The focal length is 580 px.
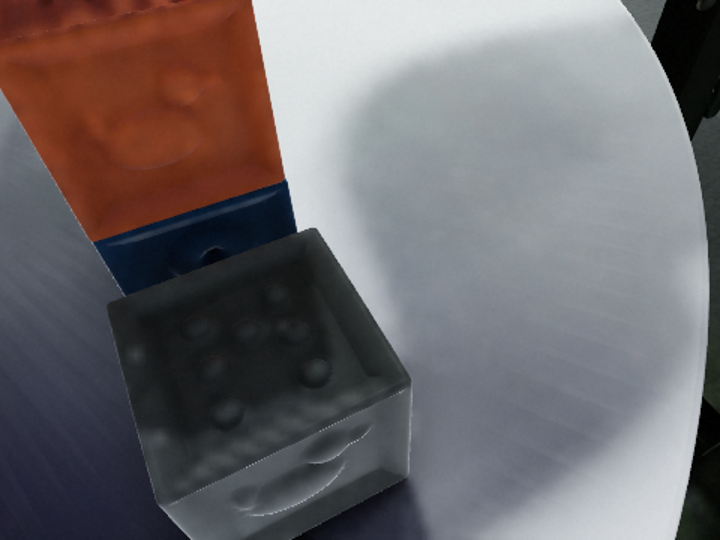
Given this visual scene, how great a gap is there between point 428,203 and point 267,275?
10.6 centimetres

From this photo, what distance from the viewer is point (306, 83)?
29.8 centimetres

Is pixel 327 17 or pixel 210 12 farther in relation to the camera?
pixel 327 17

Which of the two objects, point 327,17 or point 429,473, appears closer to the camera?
point 429,473

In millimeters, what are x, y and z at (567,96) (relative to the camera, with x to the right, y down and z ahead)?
(103, -86, 282)

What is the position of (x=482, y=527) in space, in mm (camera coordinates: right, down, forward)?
(33, 69, 155)

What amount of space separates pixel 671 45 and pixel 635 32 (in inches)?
13.97

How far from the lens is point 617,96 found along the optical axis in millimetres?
280

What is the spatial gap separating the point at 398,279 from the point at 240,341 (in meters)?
0.088

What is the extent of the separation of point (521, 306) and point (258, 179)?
0.100m

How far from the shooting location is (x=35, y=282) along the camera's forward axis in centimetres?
21.9

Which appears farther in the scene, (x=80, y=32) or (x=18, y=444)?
(x=18, y=444)

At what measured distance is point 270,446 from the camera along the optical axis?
11.5 cm

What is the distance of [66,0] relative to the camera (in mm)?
131

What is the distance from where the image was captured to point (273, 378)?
129mm

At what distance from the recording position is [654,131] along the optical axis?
0.261 metres

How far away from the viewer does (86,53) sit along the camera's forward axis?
0.408 ft
